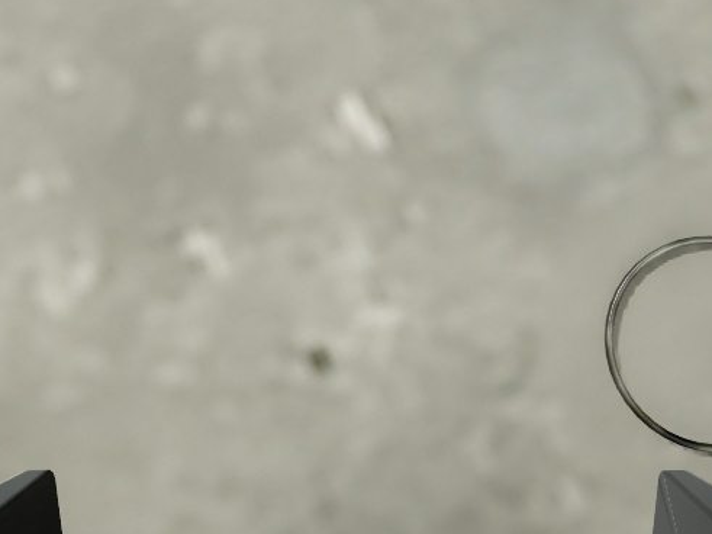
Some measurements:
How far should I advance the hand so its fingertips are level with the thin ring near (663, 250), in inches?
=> 2.7
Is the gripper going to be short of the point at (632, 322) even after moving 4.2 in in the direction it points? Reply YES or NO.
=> NO.
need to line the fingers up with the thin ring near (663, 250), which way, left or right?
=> right
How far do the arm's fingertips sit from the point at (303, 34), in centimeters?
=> 10.1
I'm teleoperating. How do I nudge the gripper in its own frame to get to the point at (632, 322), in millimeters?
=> right by 47, down by 11, forward by 66
